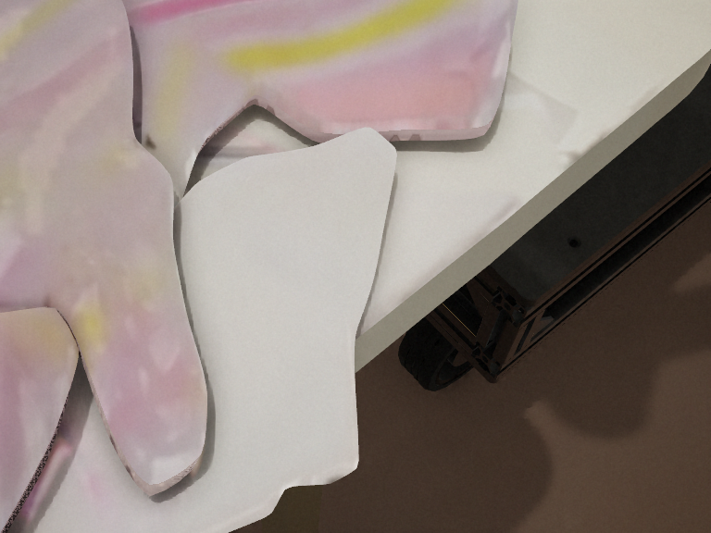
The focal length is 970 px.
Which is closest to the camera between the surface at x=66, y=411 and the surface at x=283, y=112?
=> The surface at x=66, y=411.
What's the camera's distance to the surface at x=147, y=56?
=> 0.234 m.
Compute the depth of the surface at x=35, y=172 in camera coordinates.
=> 0.198 m.
